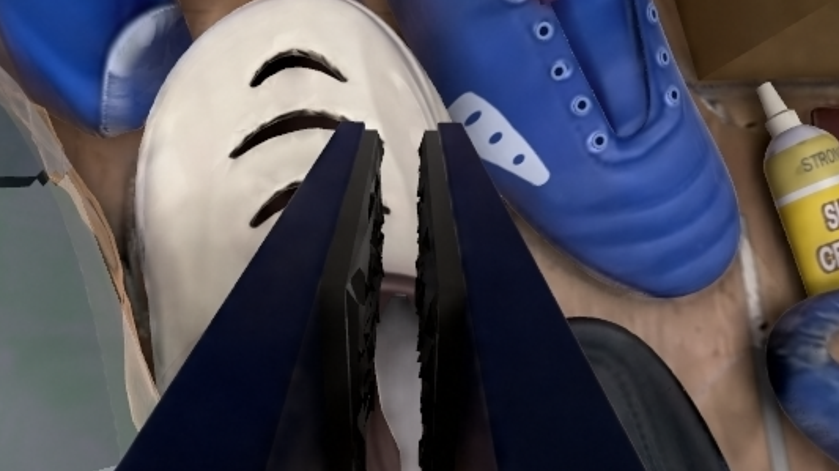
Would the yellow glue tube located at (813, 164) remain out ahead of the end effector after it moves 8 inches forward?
no
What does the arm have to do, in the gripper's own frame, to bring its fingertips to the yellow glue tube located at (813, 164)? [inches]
Move 6.5 inches to the right, 1.4 inches down and 5.7 inches forward.
